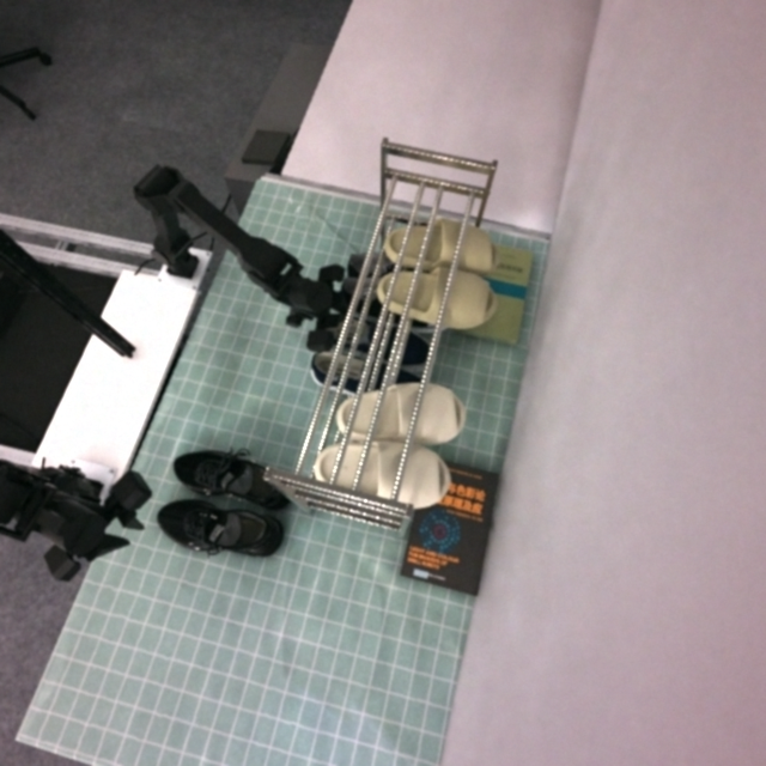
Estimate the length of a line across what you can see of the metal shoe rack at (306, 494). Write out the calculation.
Physical size: about 69.1 cm
Edges: (333, 513), (422, 148)
Size in the image = sqrt((422 - 333)^2 + (513 - 148)^2) = 376 px
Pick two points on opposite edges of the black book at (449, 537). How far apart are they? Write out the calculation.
Physical size: about 25.7 cm
Edges: (438, 586), (466, 465)
Size in the image = sqrt((466 - 438)^2 + (586 - 465)^2) = 124 px
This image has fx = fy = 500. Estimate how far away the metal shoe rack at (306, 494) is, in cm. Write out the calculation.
Distance = focal length * physical size / size in the image = 500 * 69.1 / 376 = 91.9 cm
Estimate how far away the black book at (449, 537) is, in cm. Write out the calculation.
Distance = focal length * physical size / size in the image = 500 * 25.7 / 124 = 103.6 cm
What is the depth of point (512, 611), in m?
0.751
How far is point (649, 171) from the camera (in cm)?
68.4
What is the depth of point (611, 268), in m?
0.735
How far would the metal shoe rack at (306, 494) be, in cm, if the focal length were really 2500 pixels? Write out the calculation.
Distance = focal length * physical size / size in the image = 2500 * 69.1 / 376 = 459.4 cm
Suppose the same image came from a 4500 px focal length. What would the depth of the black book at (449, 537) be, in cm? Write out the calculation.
Distance = focal length * physical size / size in the image = 4500 * 25.7 / 124 = 932.7 cm
